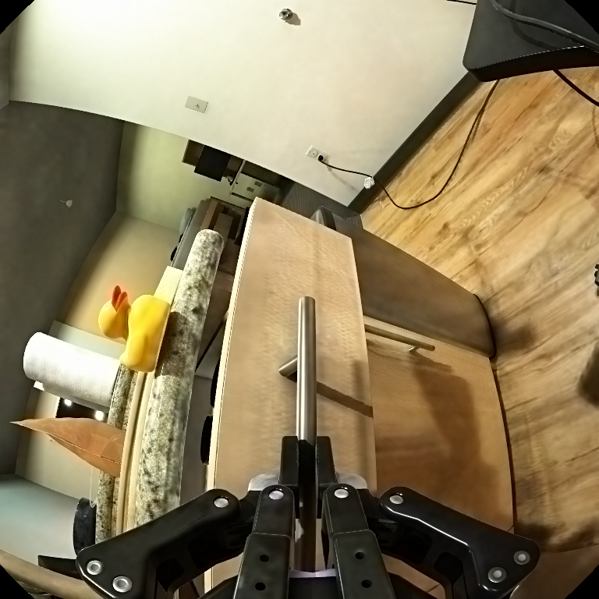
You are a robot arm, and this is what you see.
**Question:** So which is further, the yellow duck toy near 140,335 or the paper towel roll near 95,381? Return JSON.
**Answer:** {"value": "paper towel roll"}

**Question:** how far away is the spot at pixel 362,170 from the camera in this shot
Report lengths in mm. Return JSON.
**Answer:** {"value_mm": 1416}

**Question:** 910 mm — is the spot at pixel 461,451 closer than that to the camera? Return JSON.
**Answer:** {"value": true}

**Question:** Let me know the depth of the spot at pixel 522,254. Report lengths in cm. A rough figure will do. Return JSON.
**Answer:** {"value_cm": 67}

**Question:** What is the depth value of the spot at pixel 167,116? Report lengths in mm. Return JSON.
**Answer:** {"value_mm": 1109}

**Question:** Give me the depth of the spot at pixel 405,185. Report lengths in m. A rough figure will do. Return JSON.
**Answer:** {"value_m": 1.33}

